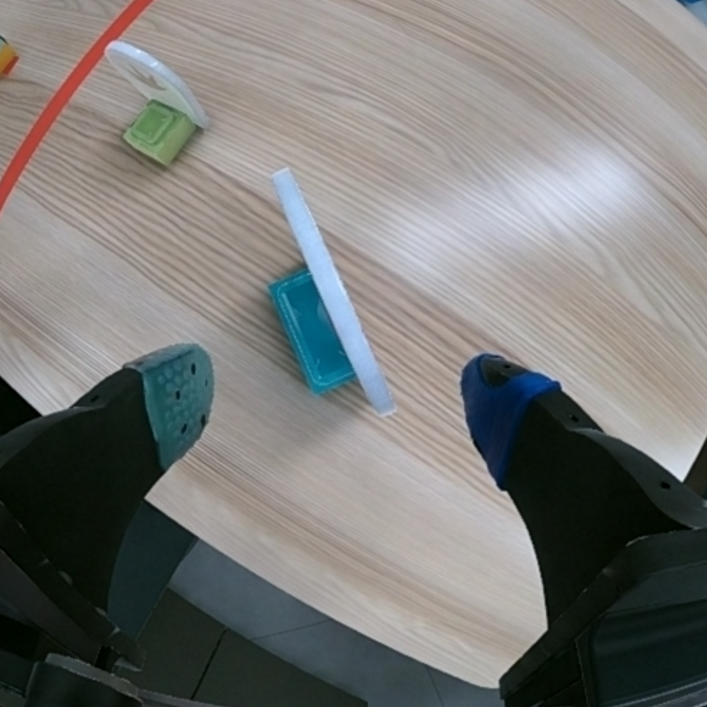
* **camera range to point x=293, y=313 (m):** 0.230
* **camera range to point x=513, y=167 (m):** 0.251
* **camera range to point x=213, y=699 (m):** 0.699
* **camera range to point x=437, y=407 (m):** 0.252
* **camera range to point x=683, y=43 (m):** 0.250
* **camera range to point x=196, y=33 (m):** 0.254
